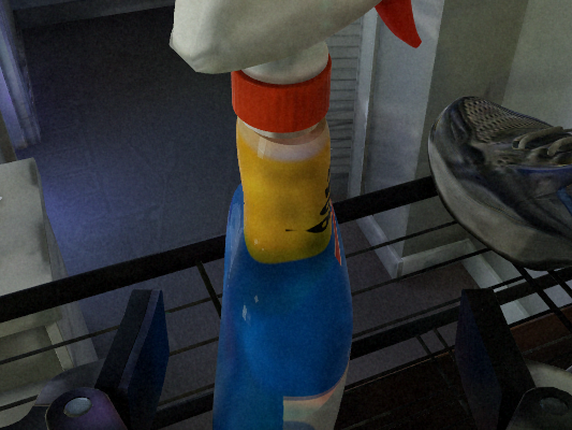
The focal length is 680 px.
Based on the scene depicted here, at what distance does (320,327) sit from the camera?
0.253 metres

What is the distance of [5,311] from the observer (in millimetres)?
408

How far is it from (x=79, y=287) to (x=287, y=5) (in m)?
0.283

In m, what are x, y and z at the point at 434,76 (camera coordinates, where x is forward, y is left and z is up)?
(1.460, -0.320, 0.298)

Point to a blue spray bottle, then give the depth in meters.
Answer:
(279,380), 0.262 meters

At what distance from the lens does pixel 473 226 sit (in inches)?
17.53

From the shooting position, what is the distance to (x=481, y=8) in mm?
1387

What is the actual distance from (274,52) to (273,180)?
50 millimetres

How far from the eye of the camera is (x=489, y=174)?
425mm

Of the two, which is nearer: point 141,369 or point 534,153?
point 141,369

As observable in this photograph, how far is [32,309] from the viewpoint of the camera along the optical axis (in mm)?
413

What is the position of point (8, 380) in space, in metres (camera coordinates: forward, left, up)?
(1.063, 0.431, -0.256)

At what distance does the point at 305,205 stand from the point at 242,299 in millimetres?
43

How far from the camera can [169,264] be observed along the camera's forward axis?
17.18 inches

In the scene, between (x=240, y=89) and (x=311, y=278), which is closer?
(x=240, y=89)

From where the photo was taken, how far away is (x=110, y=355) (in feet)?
0.470

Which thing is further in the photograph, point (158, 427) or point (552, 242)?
point (158, 427)

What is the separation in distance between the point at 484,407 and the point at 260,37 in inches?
4.43
